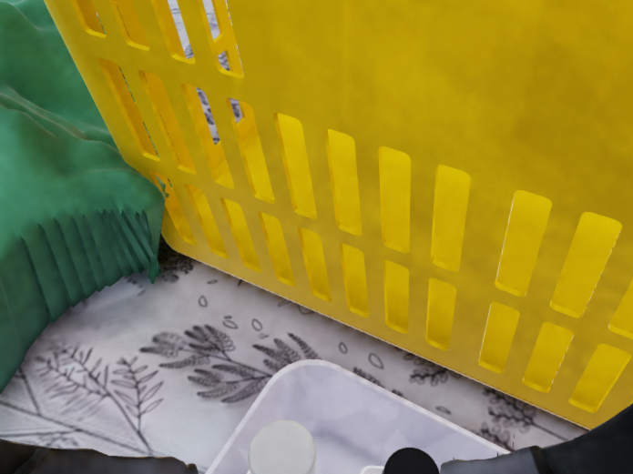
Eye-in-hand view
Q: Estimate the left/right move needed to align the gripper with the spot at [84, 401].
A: Estimate: 3.4 inches left.
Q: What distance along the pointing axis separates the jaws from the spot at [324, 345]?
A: The spot at [324, 345]: 4.8 inches.
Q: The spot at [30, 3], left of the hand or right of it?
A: Pretty sure it's left.
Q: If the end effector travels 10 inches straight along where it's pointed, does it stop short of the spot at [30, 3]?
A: no
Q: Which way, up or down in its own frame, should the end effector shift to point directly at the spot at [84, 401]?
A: You'd move down.
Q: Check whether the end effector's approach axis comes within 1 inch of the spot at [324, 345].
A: no
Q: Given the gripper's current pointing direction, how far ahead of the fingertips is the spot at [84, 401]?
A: Estimated 4.0 inches.
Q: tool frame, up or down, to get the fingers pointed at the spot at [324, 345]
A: Go down.
